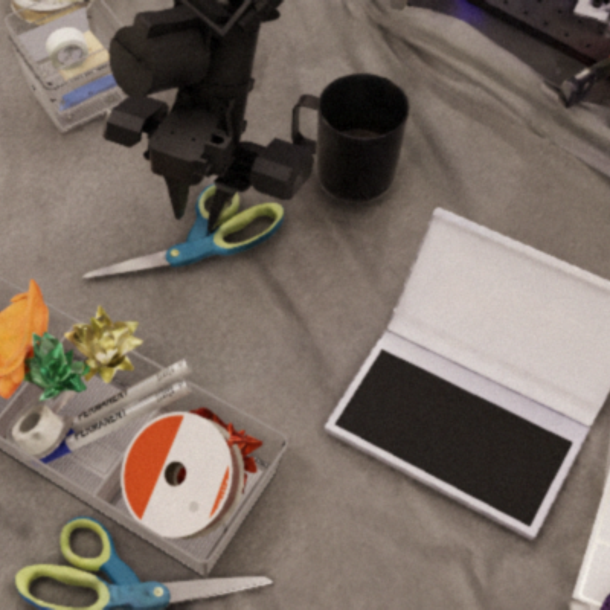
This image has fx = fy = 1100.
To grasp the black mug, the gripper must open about 112 mm.
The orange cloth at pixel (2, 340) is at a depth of 943 mm.
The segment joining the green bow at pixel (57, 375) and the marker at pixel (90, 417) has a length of 54 mm.
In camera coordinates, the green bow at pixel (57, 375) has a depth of 908 mm.
